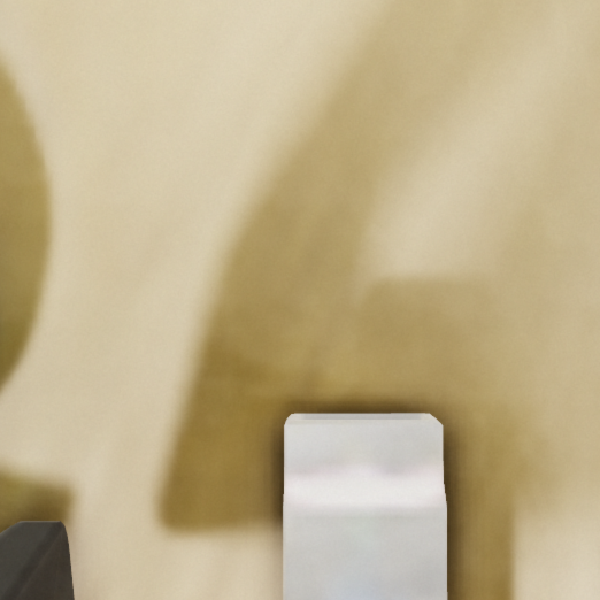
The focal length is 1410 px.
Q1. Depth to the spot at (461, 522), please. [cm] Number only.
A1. 9.6

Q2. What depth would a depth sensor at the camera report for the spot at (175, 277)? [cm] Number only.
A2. 9.7

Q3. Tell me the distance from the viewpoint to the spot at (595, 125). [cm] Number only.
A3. 9.6

